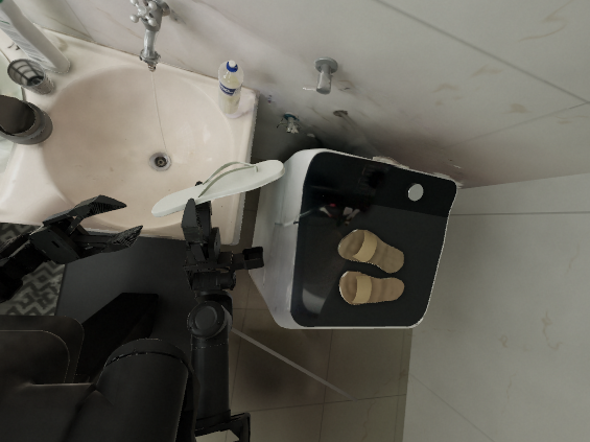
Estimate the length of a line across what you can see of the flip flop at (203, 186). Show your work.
Physical span ~ 26.5 cm
Endpoints: (158, 200), (282, 163)
Span in pixels = sqrt((282 - 158)**2 + (200 - 163)**2) = 129 px
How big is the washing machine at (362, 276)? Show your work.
Physical span ~ 43.1 cm
Endpoints: (354, 326), (375, 204)
Span in pixels = sqrt((375 - 354)**2 + (326 - 204)**2) = 124 px
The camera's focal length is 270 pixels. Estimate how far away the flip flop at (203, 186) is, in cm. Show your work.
Distance = focal length * physical span / span in pixels = 270 * 26.5 / 129 = 55.5 cm
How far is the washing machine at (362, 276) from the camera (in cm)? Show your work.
Distance = focal length * physical span / span in pixels = 270 * 43.1 / 124 = 93.8 cm
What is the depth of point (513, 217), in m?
1.489
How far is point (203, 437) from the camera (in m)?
1.532
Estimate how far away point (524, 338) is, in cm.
134.6
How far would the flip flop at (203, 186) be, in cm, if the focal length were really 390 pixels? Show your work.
Distance = focal length * physical span / span in pixels = 390 * 26.5 / 129 = 80.1 cm
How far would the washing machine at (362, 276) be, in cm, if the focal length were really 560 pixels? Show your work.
Distance = focal length * physical span / span in pixels = 560 * 43.1 / 124 = 194.6 cm
